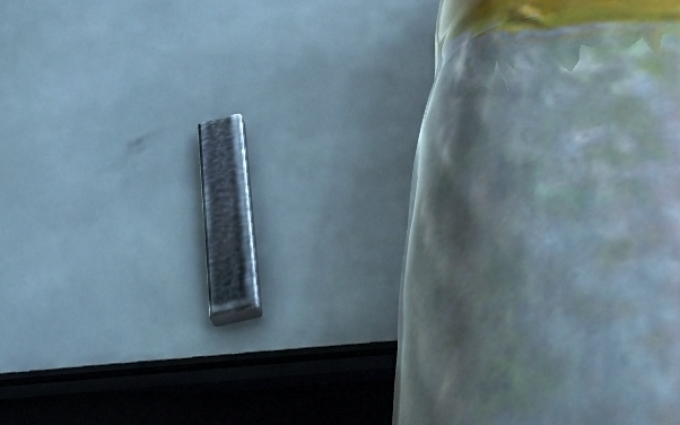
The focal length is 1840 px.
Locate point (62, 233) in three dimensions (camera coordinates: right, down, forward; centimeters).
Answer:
(-6.1, 0.5, 40.3)

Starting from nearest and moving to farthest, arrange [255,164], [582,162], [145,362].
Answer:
[582,162] → [145,362] → [255,164]

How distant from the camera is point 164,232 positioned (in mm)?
396

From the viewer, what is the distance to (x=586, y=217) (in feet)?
0.93

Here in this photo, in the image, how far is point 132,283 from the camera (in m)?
0.39

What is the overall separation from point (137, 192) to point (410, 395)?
13.8 centimetres

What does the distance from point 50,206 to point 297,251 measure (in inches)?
2.47

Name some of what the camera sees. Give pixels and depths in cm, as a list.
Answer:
- flat metal bar (228, 154): 40.1 cm

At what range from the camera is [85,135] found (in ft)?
1.39

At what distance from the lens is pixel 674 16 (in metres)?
0.31

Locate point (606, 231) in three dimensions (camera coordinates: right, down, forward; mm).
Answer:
(41, 3, 280)

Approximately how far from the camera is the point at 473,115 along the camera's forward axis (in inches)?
12.30

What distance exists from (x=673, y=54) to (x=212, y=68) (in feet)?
0.49

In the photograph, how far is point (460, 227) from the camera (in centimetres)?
29.7

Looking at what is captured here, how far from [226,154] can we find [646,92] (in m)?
0.13

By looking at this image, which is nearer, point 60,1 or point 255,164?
point 255,164

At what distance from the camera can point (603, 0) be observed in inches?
12.57

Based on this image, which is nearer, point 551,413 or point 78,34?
point 551,413
